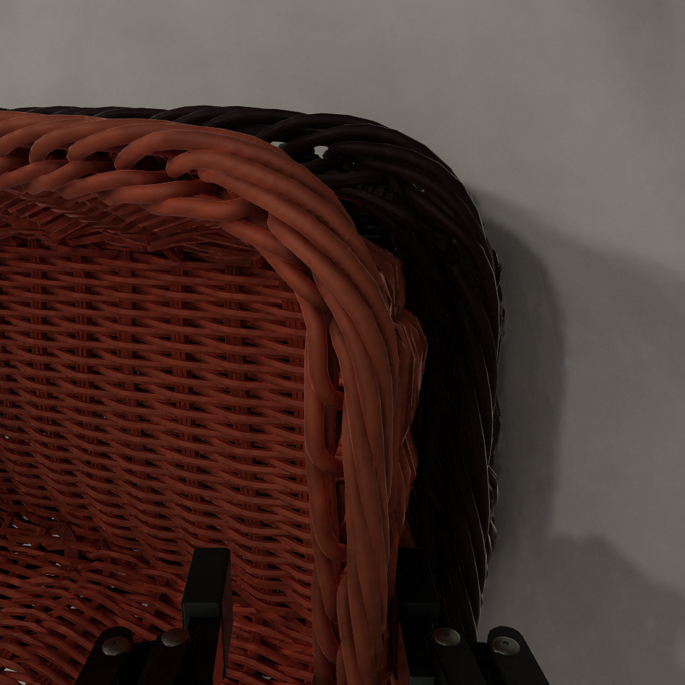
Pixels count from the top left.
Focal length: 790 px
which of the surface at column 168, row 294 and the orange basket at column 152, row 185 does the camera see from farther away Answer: surface at column 168, row 294
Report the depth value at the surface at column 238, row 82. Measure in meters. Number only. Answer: 0.296
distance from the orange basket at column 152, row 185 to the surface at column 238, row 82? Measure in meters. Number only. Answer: 0.177
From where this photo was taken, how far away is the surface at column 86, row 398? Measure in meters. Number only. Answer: 0.281
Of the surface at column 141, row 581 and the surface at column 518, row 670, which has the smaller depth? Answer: surface at column 518, row 670
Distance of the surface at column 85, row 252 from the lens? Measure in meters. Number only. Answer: 0.268
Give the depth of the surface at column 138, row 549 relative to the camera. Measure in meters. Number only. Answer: 0.301
